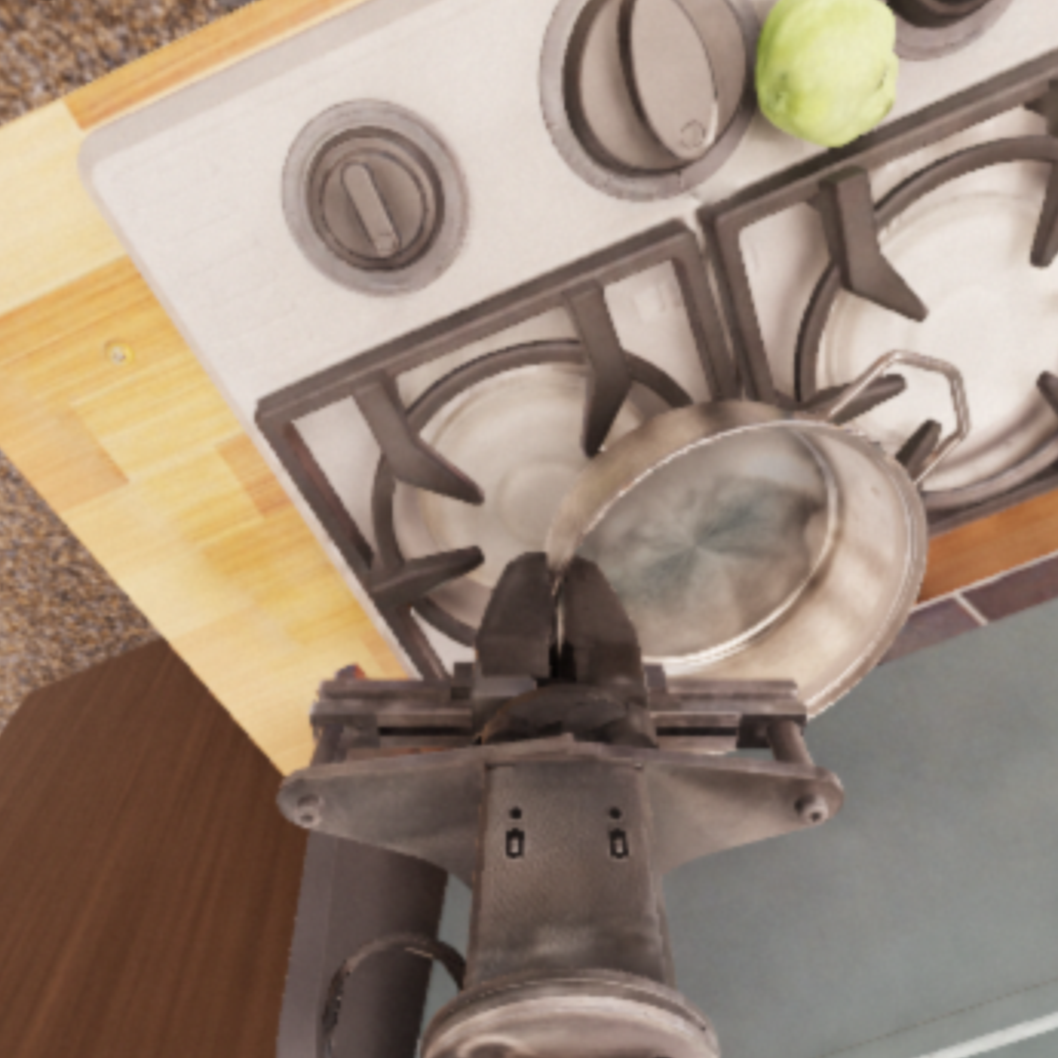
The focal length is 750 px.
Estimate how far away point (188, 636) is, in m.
0.27
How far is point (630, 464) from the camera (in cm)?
16.7
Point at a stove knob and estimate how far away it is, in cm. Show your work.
Pixel: (387, 207)
Opposite edges: (303, 199), (443, 199)
Apparent span = 443 - 303 = 140 px
Real span ≈ 3.5 cm
Distance = focal length · real span / apparent span = 750 · 3.5 / 140 = 18.8 cm
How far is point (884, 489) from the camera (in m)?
0.18
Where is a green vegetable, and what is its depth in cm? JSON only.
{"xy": [823, 35], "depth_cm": 16.7}
